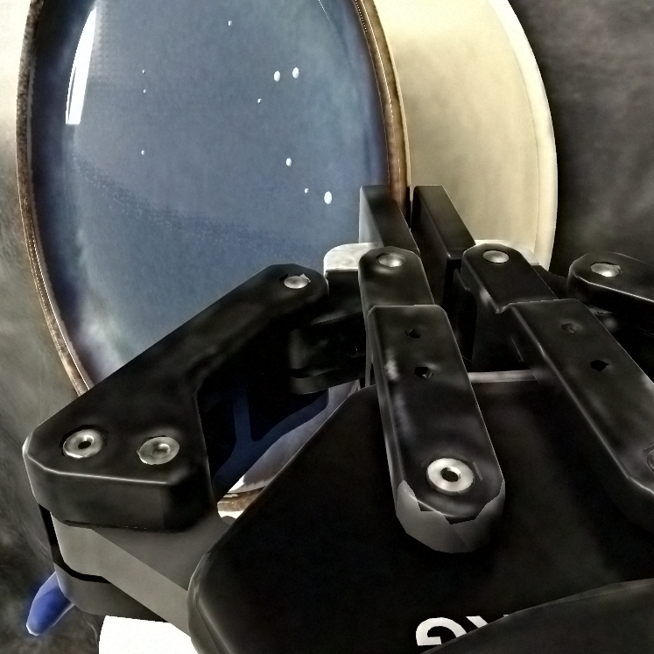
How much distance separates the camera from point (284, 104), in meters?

0.197

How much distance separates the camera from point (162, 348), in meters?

0.106

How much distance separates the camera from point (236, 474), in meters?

0.118

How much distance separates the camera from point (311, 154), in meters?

0.194

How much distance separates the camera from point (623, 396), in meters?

0.090

